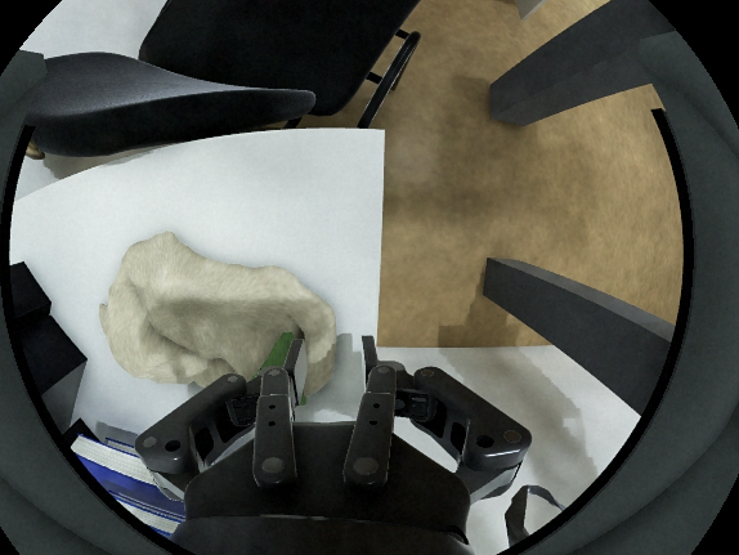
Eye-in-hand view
1. how far is the surface at (83, 216) in front of gripper along the direction its pointing
Around 31 mm to go.
2. Is the surface at (83, 216) left or right of the gripper, and by how much?
Probably 219 mm left.
3. Before grasping the surface at (79, 316), what lateral and vertical alignment move is needed?
Approximately 252 mm left and 9 mm up.
4. gripper has to go left to reach the surface at (98, 192)? (yes/no)
Yes.
5. Teleop question: on the wrist feed, do I drive up or down to aim at the surface at (83, 216)?
Should be up.
